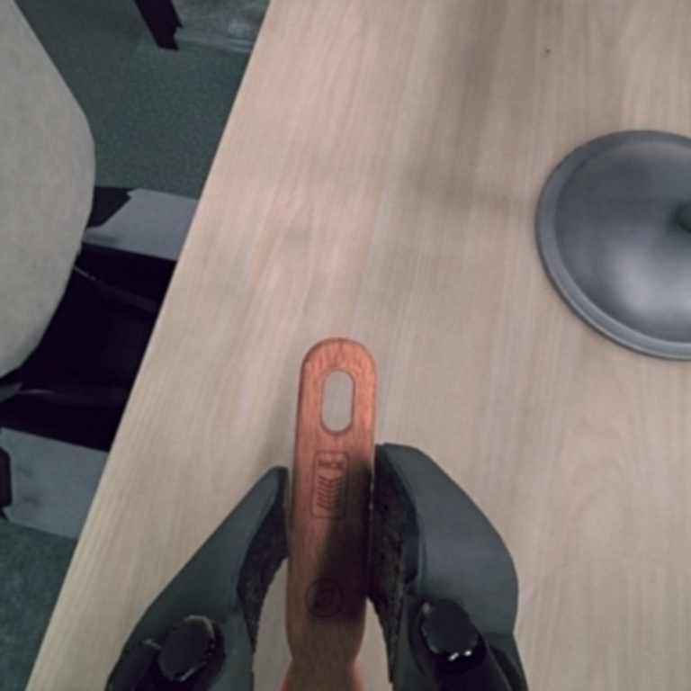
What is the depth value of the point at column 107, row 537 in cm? ~16.3 centimetres.
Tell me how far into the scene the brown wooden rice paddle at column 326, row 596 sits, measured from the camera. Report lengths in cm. ~9.6 centimetres.
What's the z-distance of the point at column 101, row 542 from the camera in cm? ~16.2 centimetres.
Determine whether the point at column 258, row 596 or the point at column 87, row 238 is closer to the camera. The point at column 258, row 596.
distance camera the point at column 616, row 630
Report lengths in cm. ~15.5 centimetres.
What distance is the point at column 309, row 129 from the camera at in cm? ~21.0 centimetres.
